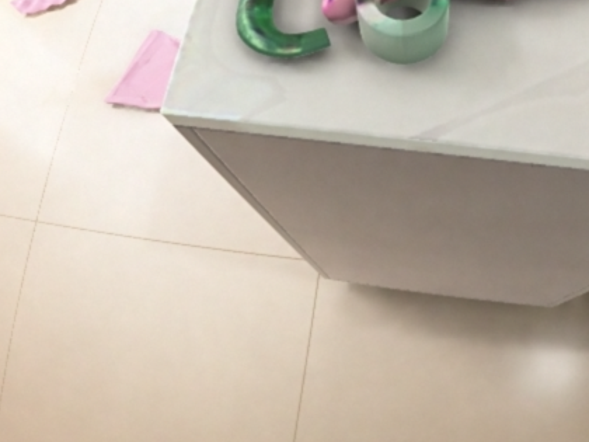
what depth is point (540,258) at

20.8 inches

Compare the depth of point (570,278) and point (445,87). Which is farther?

point (570,278)

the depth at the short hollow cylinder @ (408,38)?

11.0 inches

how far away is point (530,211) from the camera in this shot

15.1 inches

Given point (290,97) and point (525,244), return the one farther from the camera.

point (525,244)

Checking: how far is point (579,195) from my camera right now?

13.1 inches

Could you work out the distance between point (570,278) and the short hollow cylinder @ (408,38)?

17.5 inches

